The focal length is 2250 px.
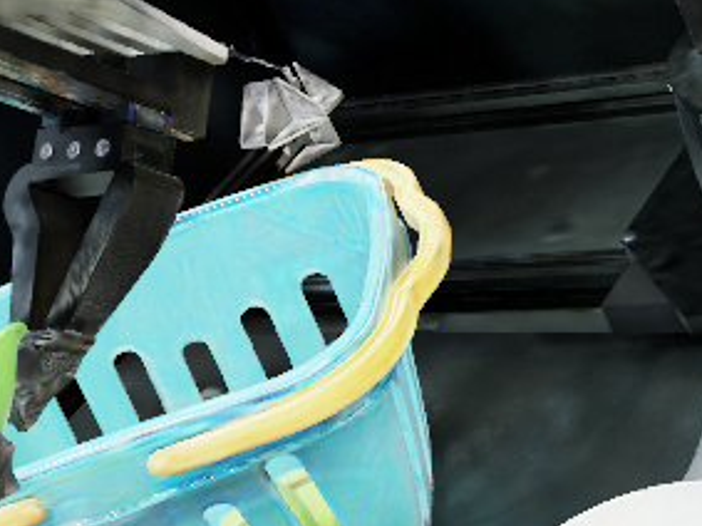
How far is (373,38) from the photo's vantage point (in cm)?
130.1

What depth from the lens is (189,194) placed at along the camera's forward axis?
1.300 metres

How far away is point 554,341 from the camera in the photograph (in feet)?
3.404

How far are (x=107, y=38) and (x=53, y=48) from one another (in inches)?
1.41

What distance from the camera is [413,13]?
4.207ft

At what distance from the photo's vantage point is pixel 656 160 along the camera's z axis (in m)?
1.144

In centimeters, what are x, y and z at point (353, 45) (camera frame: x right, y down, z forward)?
(0.1, -12.6, 130.9)

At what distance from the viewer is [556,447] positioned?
0.961m

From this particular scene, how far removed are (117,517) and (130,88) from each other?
0.277 meters

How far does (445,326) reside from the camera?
1090mm

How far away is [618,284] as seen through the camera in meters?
0.992

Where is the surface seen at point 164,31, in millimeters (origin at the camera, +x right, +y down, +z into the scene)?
(-51, -64, 620)

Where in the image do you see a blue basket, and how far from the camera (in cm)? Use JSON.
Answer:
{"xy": [130, 485], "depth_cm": 85.2}
